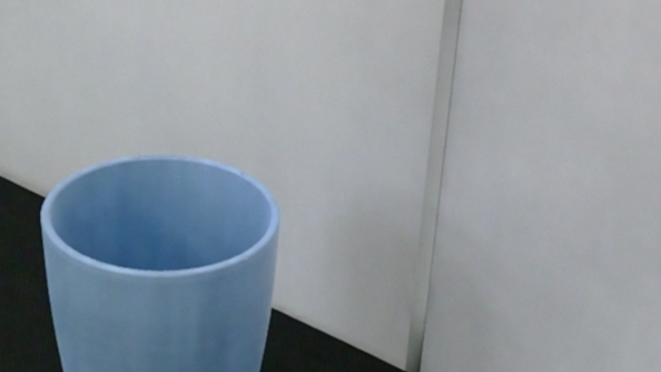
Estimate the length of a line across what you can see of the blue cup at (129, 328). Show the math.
Actual span ≈ 7.1 cm
Endpoints: (54, 328), (268, 328)
Span in the image = 268 − 54 = 214 px
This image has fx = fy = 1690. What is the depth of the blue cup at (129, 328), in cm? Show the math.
Distance = focal length × actual span ÷ span in the image = 1690 × 7.1 ÷ 214 = 56.1 cm
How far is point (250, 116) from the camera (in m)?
0.671
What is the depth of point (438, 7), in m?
0.582
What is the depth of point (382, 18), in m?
0.602
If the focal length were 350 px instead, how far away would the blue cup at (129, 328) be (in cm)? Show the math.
Distance = focal length × actual span ÷ span in the image = 350 × 7.1 ÷ 214 = 11.6 cm
